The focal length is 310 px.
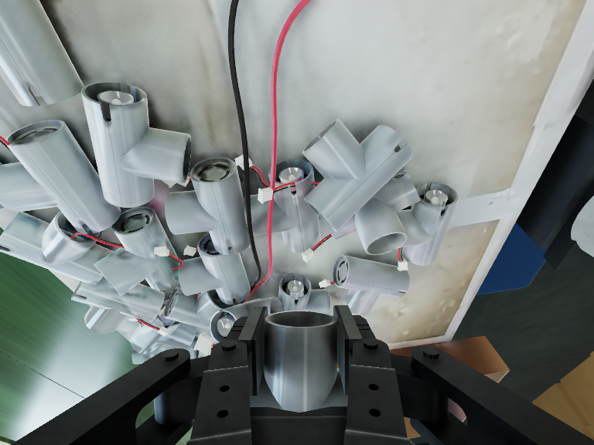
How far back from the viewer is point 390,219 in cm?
22.5

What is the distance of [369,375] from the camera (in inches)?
3.22

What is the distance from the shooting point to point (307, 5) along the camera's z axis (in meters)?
0.17

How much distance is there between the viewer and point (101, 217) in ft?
0.73

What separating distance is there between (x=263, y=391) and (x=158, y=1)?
0.652 feet

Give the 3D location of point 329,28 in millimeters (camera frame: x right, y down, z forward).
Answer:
(19, -112, 179)

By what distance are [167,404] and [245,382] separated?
0.118 ft

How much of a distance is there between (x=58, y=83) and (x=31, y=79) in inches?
0.42

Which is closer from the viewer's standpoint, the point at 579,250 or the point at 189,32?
the point at 189,32

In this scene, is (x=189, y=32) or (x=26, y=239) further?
(x=26, y=239)

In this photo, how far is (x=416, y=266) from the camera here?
34.6 centimetres

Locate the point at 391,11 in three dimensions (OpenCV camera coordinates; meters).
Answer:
(0.054, -0.120, 0.176)

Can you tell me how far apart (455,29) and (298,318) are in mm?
192

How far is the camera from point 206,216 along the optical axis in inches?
8.90

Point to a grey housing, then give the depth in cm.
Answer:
(139, 239), 23.6 cm

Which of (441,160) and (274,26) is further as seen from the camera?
(441,160)

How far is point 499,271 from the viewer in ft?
2.29

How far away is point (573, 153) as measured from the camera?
28.8 cm
